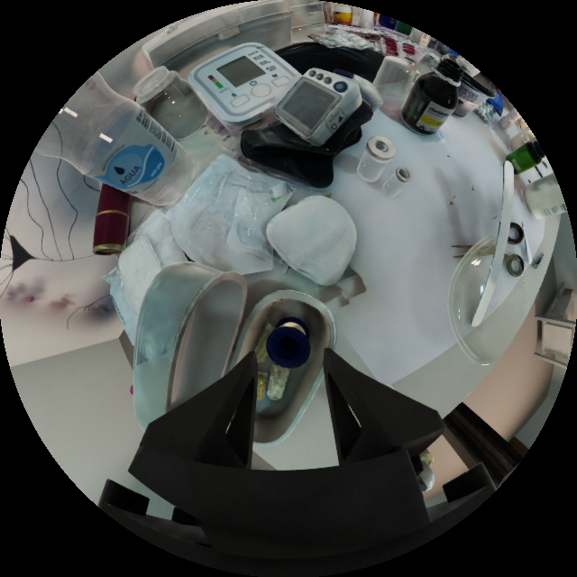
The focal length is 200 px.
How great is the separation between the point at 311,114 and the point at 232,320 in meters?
0.160

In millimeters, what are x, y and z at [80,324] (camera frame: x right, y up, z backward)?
(-1056, -181, -607)

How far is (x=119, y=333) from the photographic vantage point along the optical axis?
1.024 metres

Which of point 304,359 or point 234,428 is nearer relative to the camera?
point 234,428

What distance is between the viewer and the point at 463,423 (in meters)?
0.328

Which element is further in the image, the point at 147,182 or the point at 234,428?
the point at 147,182

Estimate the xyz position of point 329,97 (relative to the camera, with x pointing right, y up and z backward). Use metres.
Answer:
(0.031, 0.143, -0.099)

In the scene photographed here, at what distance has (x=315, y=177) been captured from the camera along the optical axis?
0.154 m

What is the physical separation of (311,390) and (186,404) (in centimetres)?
10.3

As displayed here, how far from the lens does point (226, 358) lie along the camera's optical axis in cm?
13.3

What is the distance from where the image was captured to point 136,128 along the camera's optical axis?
0.256 ft

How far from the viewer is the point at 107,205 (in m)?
0.148

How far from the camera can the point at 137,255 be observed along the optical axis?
0.177 m

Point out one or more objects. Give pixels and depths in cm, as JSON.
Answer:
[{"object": "water bottle", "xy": [120, 142], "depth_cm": 7.4}, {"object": "little glass vial", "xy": [395, 188], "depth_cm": 14.0}]

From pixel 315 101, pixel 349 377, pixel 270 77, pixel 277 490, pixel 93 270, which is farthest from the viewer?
pixel 93 270

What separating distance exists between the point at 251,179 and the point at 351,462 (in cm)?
21.4

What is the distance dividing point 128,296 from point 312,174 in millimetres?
235

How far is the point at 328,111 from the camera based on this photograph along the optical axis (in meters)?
0.100
